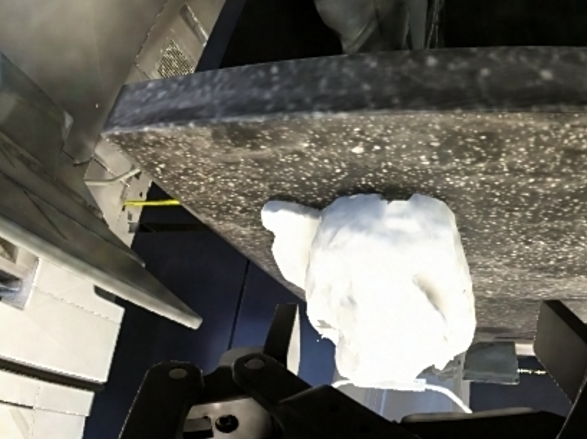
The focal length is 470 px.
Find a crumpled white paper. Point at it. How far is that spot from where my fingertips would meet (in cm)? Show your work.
Where the fingertips would meet: pixel (417, 313), depth ≈ 16.7 cm
Crumpled white paper: pixel (418, 310), depth ≈ 20.5 cm
Ahead = object depth - fingertip depth = 20.5 - 16.7 = 3.8 cm
Right of the fingertips ≈ 0.8 cm
Down from the fingertips ≈ 0.8 cm
Straight-line distance = sqrt(ahead^2 + right^2 + down^2) = sqrt(3.8^2 + 0.8^2 + 0.8^2) = 4.0 cm
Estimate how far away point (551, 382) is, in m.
0.637
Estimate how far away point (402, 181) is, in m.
0.218
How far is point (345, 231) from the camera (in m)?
0.216
